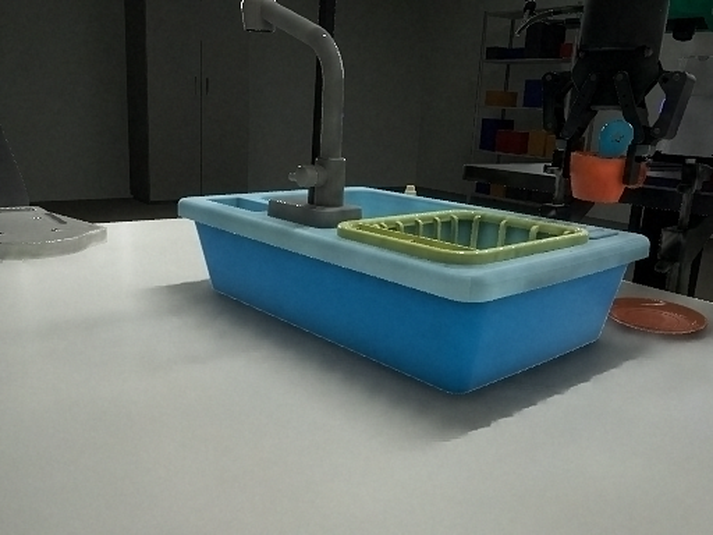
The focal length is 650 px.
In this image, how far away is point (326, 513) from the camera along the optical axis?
0.322 metres

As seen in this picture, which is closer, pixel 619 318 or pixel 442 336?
pixel 442 336

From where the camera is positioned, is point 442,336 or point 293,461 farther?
point 442,336

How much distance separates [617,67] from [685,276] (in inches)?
13.91

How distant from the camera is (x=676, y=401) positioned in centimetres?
47.4

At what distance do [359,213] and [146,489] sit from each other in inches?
11.79

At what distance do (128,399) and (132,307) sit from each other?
0.206 metres

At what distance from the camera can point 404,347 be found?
1.587 ft

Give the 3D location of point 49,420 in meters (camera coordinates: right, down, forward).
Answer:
(-0.189, 0.094, 0.400)

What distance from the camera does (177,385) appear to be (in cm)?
45.8

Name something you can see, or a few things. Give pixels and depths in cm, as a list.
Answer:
- orange dish [653,311]: 68.4 cm
- light blue toy sink [302,216]: 55.1 cm
- orange-red container [600,180]: 61.6 cm
- blue utensil [627,130]: 57.6 cm
- yellow-green dish rack [435,250]: 43.5 cm

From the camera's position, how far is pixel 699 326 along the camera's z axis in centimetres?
62.9

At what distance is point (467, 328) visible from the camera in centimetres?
43.8

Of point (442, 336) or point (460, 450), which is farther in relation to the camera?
point (442, 336)

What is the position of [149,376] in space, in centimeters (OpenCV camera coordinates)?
(-14.9, 7.9, 46.9)

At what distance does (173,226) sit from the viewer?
1031 mm

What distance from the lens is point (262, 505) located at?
326 mm

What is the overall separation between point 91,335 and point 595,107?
0.506 meters
